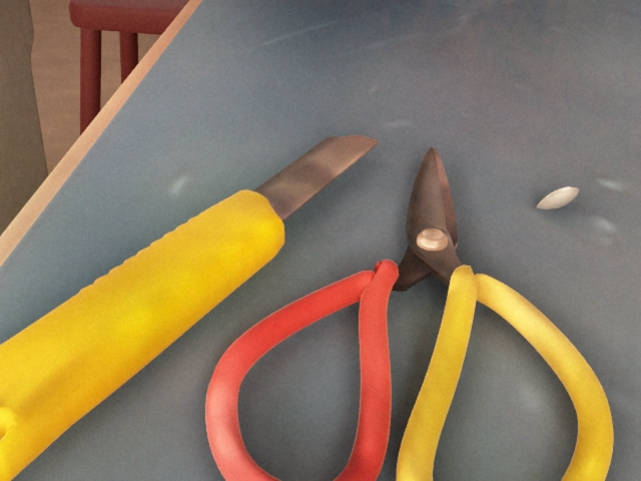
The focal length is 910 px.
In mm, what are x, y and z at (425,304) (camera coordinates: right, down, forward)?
(29, 18, 255)

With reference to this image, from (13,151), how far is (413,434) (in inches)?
17.29

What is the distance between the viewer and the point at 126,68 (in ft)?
6.40

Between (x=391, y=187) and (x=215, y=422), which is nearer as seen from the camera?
(x=215, y=422)

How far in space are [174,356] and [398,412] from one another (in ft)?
0.20

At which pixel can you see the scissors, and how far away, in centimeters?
[596, 425], 20.4 centimeters

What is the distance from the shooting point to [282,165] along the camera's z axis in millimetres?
320

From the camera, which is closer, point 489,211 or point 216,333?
point 216,333

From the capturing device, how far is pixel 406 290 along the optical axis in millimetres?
254

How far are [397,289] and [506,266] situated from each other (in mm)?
39

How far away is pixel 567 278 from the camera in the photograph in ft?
0.88

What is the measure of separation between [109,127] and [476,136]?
0.14 metres

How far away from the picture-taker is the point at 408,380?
229mm

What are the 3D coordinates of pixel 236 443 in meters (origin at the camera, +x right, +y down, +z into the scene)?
(-0.018, 0.044, 0.195)

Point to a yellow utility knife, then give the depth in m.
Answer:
(144, 305), 0.222 m

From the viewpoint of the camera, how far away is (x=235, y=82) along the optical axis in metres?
0.38

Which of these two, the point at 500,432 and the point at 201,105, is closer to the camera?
the point at 500,432

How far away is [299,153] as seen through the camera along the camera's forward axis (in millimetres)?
328

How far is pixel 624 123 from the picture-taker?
1.170ft
